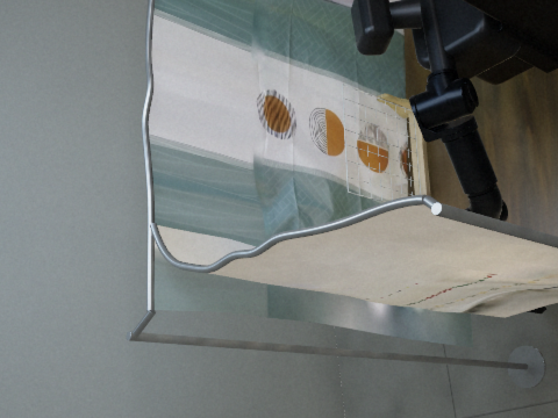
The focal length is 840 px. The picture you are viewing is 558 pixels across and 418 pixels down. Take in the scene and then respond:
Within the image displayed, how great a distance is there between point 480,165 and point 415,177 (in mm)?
778

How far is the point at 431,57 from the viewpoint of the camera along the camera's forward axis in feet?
6.534

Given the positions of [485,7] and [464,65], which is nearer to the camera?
[485,7]

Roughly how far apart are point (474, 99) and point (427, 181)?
2.556 ft

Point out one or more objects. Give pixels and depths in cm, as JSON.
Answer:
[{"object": "light wooden rack stand", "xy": [416, 185], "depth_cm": 271.2}]

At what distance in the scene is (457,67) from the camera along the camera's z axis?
6.677ft

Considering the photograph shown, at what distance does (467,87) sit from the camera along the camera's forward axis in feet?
6.241

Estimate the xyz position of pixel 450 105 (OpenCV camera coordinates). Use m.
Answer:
(0.392, -0.238, 1.911)

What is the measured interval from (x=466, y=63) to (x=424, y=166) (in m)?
0.721

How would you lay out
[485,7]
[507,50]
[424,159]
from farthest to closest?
[424,159] → [507,50] → [485,7]

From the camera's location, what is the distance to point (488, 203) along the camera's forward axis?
1966 millimetres

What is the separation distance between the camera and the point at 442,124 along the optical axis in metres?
1.984

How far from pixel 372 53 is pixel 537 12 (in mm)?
391

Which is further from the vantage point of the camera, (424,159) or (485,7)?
(424,159)

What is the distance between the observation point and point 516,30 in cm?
196.9

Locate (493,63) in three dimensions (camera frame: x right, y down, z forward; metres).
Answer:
(0.522, -0.355, 2.031)

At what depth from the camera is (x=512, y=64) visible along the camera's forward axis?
2.098 metres

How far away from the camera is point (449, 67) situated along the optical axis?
6.445 feet
